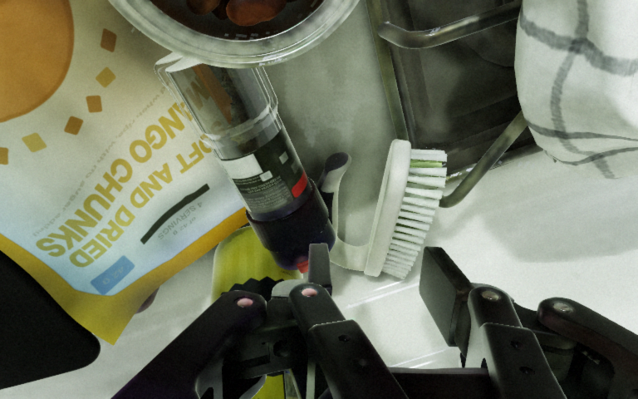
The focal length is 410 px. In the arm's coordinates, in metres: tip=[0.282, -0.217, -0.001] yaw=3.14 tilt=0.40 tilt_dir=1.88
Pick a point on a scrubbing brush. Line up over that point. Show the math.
Scrubbing brush: pixel (405, 164)
Spot straight below the gripper: (341, 172)
Error right in the image ≈ 0.030 m
Error up in the image ≈ 0.013 m
Image right, in the arm's axes = (cos(yaw), sin(yaw)) = (cos(3.14), sin(3.14)) = (-1.000, 0.002)
Image up, in the arm's axes = (-sin(yaw), cos(yaw)) = (-0.002, -1.000)
Move = error right * image right + error up * image up = 0.030 * (-1.000, 0.002) + 0.013 * (-0.002, -1.000) = (-0.030, -0.013) m
Target = tip + move = (0.282, -0.217) + (-0.030, -0.013) = (0.252, -0.230) m
Length of the move = sqrt((-0.030)^2 + (-0.013)^2) = 0.033 m
Lined up before moving (within 0.02 m)? 0.033 >= 0.02, so no
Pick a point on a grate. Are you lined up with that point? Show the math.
Grate: pixel (397, 35)
Spot straight below the gripper: (341, 172)
Error right in the image ≈ 0.019 m
Error up in the image ≈ 0.072 m
Image right, in the arm's axes = (cos(yaw), sin(yaw)) = (cos(3.14), sin(3.14)) = (-1.000, 0.002)
Image up, in the arm's axes = (-sin(yaw), cos(yaw)) = (-0.002, -1.000)
Move = error right * image right + error up * image up = 0.019 * (-1.000, 0.002) + 0.072 * (-0.002, -1.000) = (-0.019, -0.072) m
Target = tip + move = (0.282, -0.217) + (-0.019, -0.072) = (0.263, -0.289) m
Length of the move = sqrt((-0.019)^2 + (-0.072)^2) = 0.074 m
Lined up (within 0.02 m)? 0.074 >= 0.02, so no
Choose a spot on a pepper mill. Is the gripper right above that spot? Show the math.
Pepper mill: pixel (247, 145)
Spot straight below the gripper: (341, 172)
Error right in the image ≈ -0.048 m
Error up in the image ≈ 0.031 m
Image right, in the arm's axes = (cos(yaw), sin(yaw)) = (cos(3.14), sin(3.14)) = (-1.000, 0.002)
Image up, in the arm's axes = (-sin(yaw), cos(yaw)) = (-0.002, -1.000)
Move = error right * image right + error up * image up = -0.048 * (-1.000, 0.002) + 0.031 * (-0.002, -1.000) = (0.048, -0.031) m
Target = tip + move = (0.282, -0.217) + (0.048, -0.031) = (0.330, -0.248) m
Length of the move = sqrt(0.048^2 + (-0.031)^2) = 0.057 m
Lined up (within 0.02 m)? 0.057 >= 0.02, so no
